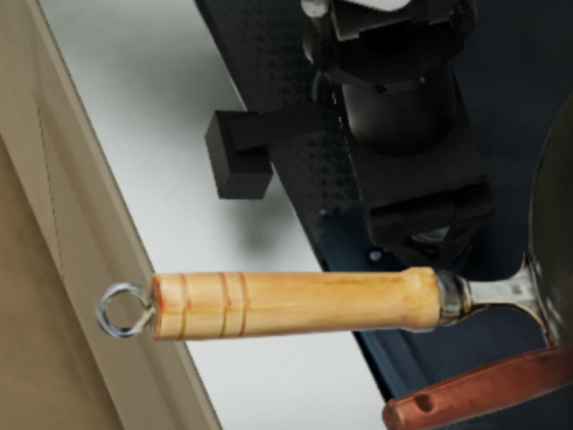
(1) What's the as-the-crow-flies distance from the metal spatula @ x=517, y=387 to the spot at x=316, y=422?
A) 0.12 m
B) 0.22 m
Solution: B) 0.22 m
(2) Any idea how far the spot at x=162, y=83 is from the spot at x=404, y=224?
A) 0.15 m
B) 0.23 m
Solution: B) 0.23 m
(3) In this picture, how far from the camera is the metal spatula @ x=517, y=387?
A) 1.29 m
B) 0.63 m
Solution: A) 1.29 m
